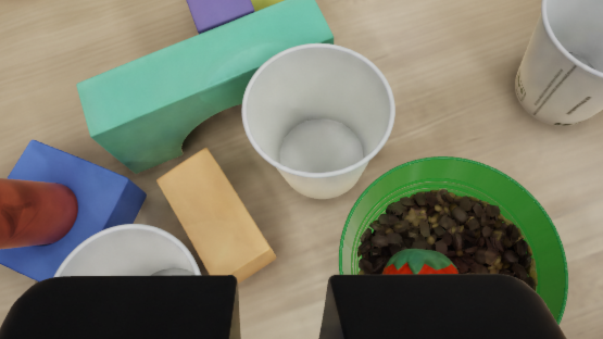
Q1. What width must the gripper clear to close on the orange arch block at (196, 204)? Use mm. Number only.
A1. 37

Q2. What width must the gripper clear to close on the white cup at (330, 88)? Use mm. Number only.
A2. 80

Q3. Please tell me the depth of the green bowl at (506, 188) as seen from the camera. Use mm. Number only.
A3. 319

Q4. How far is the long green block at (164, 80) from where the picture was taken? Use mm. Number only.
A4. 324

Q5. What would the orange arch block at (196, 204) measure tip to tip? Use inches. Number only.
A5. 3.2

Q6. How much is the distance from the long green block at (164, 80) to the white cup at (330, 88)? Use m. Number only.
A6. 0.100

